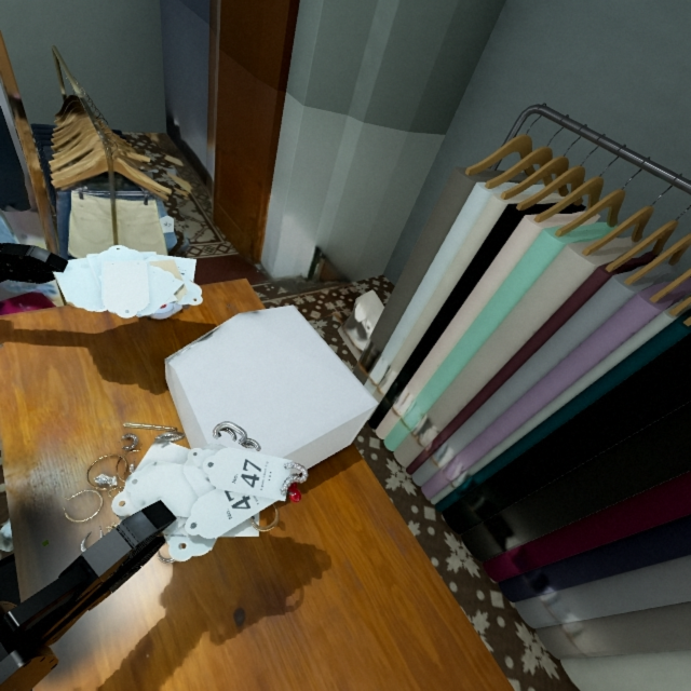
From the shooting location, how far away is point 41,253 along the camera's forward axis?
550 millimetres

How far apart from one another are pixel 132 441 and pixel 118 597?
0.757ft

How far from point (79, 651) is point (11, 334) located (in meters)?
0.560

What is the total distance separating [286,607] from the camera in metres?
0.535

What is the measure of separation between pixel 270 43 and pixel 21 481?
2.096m

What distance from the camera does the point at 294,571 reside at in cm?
56.8

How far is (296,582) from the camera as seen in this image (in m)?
0.559

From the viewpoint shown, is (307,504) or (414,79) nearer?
(307,504)

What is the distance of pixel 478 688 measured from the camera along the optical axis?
0.537m

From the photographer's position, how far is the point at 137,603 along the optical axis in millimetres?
491

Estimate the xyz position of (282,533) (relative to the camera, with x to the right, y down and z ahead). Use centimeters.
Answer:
(-10.4, 31.0, 59.9)

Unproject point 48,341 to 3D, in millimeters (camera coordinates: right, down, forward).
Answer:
(-575, -7, 704)

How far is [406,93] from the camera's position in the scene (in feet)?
6.310

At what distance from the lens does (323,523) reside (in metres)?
0.629

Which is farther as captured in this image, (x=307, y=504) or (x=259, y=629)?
(x=307, y=504)

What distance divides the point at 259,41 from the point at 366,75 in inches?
22.07

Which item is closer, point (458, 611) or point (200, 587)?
point (200, 587)
